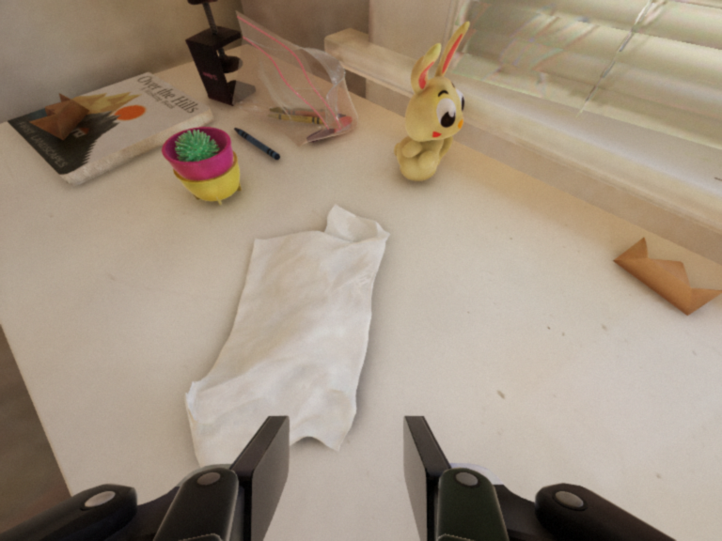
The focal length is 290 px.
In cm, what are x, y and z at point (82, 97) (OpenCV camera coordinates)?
(-36.8, -22.9, 39.0)

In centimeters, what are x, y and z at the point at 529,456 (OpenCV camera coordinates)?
(10.4, 11.5, 18.1)

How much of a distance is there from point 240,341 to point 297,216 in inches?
5.50

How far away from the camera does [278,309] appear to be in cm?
22.0

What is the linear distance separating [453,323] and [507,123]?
20.1 centimetres

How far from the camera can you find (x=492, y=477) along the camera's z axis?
0.07 m

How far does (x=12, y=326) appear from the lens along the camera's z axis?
0.739 ft

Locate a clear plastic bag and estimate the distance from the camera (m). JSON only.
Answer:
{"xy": [266, 85], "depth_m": 0.356}

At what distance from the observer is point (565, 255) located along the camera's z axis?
0.27m

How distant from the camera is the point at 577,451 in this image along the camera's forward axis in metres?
0.18

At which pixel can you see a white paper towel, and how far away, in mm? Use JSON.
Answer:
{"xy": [285, 294], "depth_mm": 227}

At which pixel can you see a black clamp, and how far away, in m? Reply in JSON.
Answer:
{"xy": [206, 68], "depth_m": 0.384}

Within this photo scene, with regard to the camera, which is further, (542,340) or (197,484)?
(542,340)

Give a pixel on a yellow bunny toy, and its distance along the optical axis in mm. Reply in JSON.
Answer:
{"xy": [436, 125], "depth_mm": 262}

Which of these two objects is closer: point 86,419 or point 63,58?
point 86,419

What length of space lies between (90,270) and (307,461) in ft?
0.80

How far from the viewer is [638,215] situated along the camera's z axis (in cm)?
29.2

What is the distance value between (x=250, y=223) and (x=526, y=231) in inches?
10.63

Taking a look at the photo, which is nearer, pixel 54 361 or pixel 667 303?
pixel 54 361

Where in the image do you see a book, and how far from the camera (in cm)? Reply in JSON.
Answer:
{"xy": [147, 105], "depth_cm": 38.1}

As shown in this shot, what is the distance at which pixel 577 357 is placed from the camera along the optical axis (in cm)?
21.7

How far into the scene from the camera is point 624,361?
216mm
